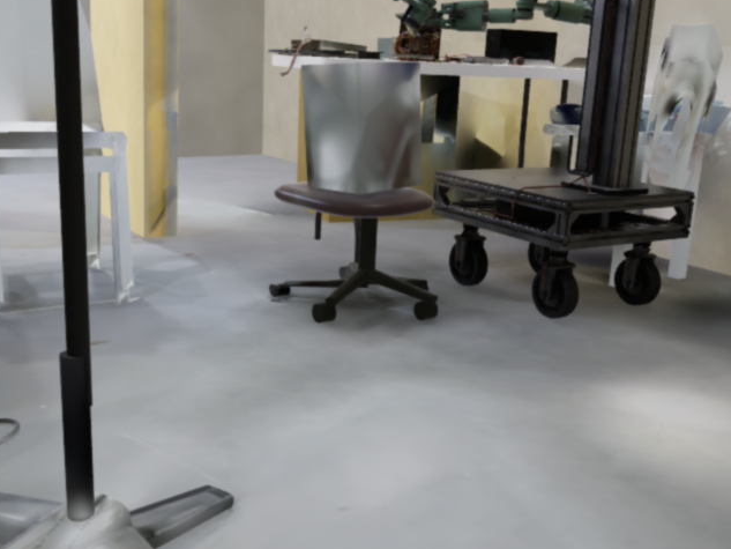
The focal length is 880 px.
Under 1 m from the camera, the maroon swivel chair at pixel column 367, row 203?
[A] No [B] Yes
A

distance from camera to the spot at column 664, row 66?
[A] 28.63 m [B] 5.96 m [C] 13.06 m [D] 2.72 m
D

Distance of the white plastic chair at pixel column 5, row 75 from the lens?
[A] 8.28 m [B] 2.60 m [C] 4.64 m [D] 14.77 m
B

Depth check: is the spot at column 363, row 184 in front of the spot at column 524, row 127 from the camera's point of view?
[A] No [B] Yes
B

